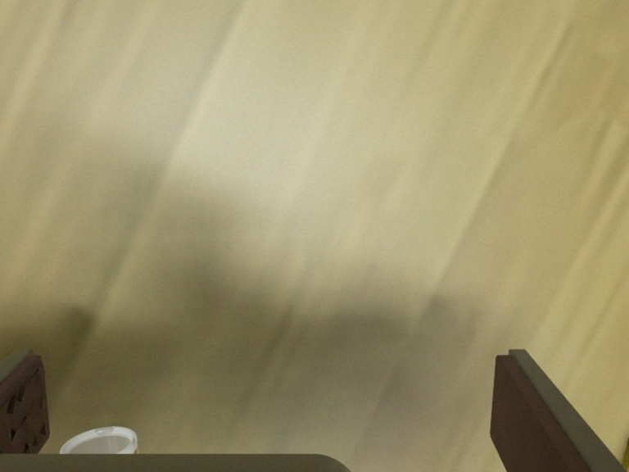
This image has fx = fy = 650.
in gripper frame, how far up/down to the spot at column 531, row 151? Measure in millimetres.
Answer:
Up 43 millimeters
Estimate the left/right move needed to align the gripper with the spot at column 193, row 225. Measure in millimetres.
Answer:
Left 24 millimeters
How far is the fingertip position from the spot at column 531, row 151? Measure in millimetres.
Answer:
110 millimeters
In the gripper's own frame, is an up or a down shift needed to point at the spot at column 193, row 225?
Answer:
Up
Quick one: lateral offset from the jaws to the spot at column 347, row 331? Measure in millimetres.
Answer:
Right 19 millimeters
